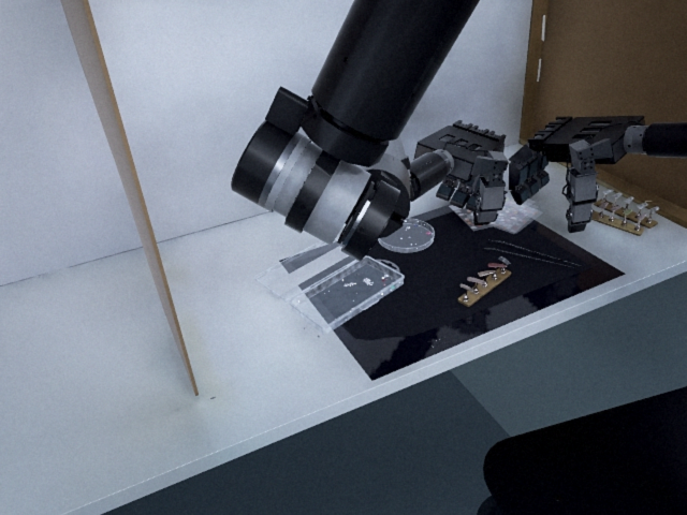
Prompt: How far does the camera sit from pixel (628, 218)?
(A) 1.906 meters
(B) 1.024 meters
(C) 3.547 meters
Response: (B) 1.024 meters

Prompt: Work out how far the wooden strip @ (480, 285) is from the camera's viewpoint.
(A) 2.469 meters
(B) 0.880 meters
(C) 1.751 meters
(D) 1.242 meters
Response: (B) 0.880 meters

Prompt: camera to the clear plastic box @ (321, 296) longer than camera to pixel (96, 453)?
(A) No
(B) Yes
Response: (B) Yes

Prompt: Looking at this photo, is pixel (259, 247) farther from the camera than pixel (341, 349)?
(A) Yes
(B) No
Response: (A) Yes

